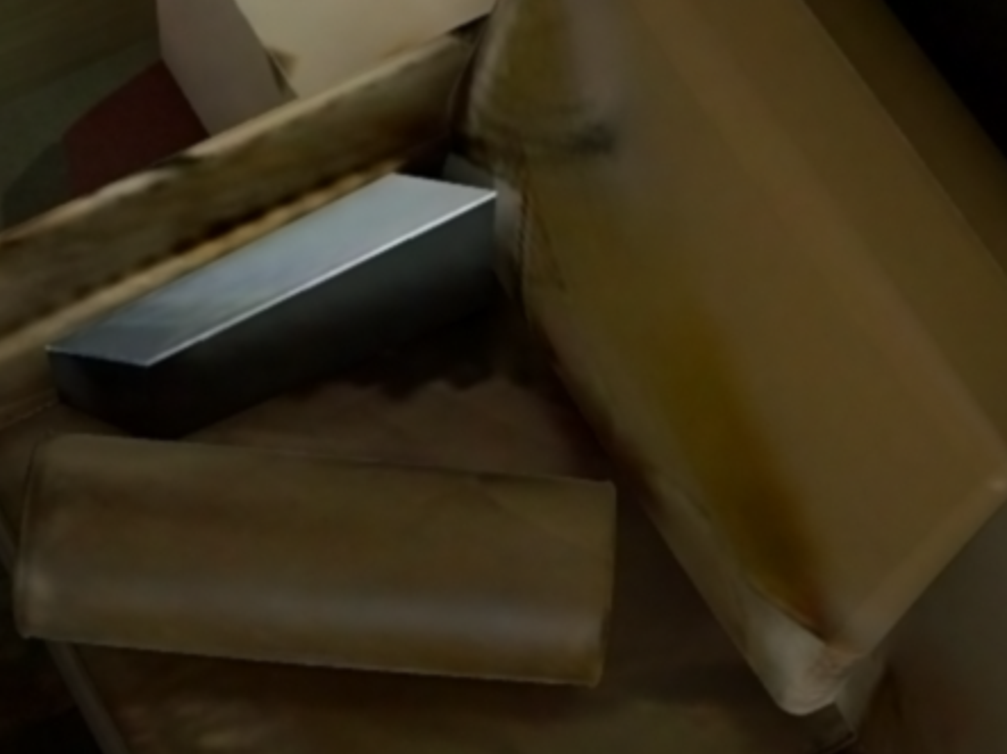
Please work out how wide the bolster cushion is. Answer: Approx. 0.17 meters.
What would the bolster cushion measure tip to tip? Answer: Approx. 0.48 meters.
